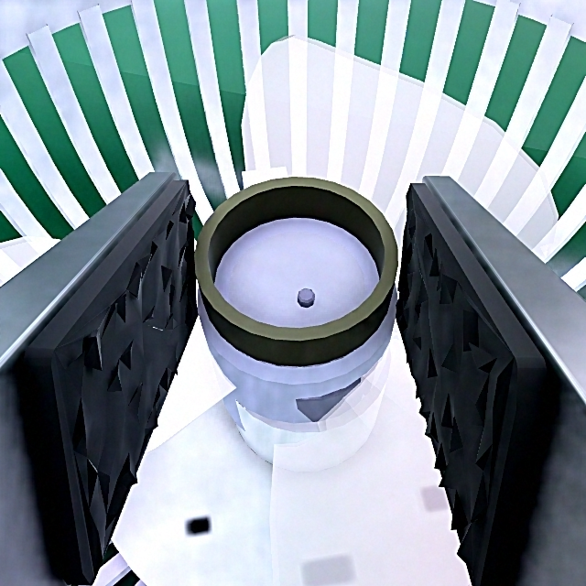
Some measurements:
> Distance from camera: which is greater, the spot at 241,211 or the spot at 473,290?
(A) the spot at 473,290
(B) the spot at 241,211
(B) the spot at 241,211
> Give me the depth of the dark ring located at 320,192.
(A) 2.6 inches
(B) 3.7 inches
(B) 3.7 inches
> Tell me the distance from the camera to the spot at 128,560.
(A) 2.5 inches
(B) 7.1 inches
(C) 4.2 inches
(C) 4.2 inches
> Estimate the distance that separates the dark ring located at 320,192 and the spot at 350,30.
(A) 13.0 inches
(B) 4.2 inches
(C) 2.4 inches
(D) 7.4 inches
(C) 2.4 inches
